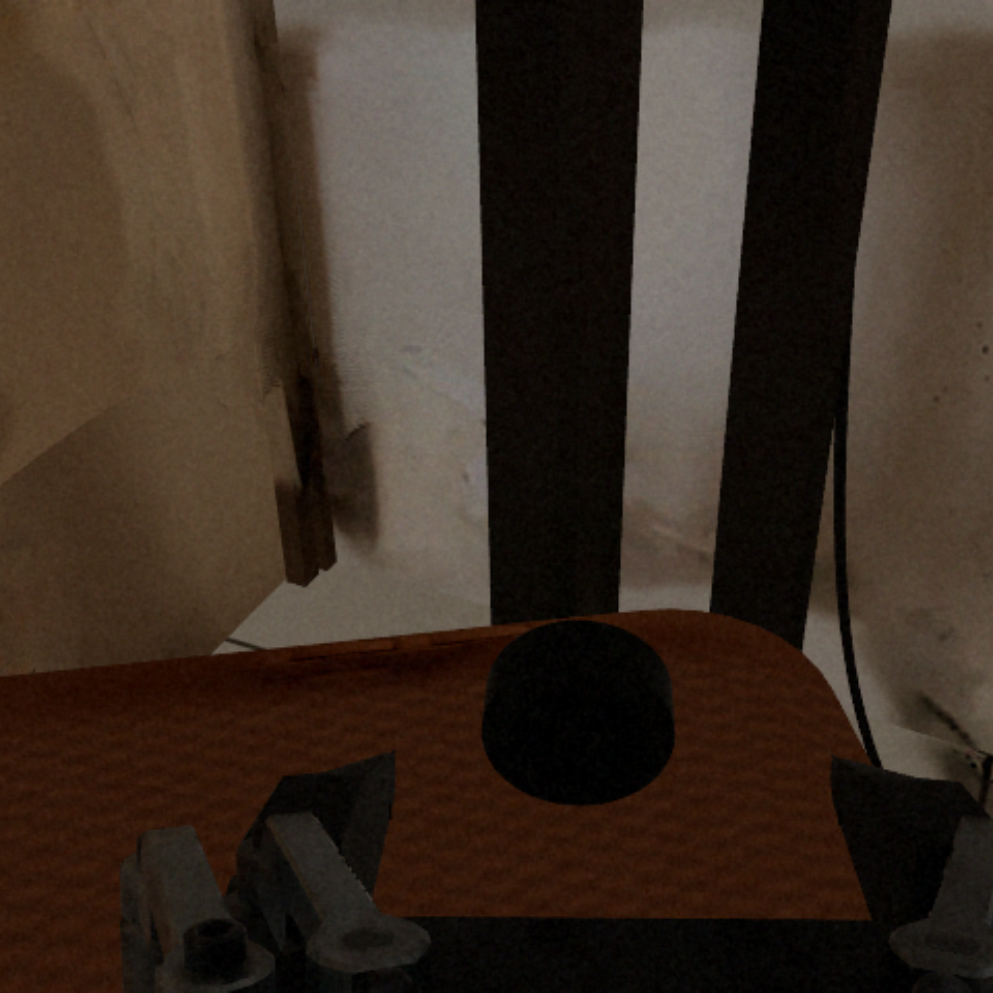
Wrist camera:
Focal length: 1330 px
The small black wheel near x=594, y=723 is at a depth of 11.0 inches.
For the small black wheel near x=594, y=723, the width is 1.6 inches.
